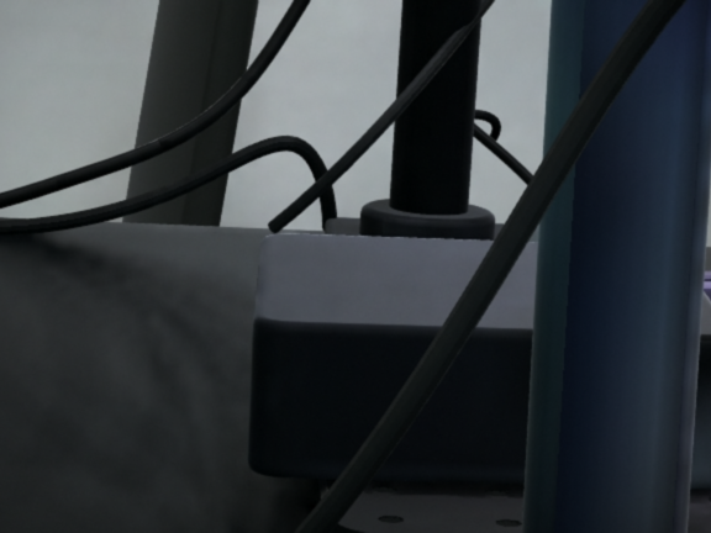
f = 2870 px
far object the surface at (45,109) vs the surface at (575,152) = surface at (45,109)
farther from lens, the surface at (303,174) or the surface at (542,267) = surface at (303,174)
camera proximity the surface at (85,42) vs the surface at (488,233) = surface at (488,233)
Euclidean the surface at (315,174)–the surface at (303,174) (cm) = 106
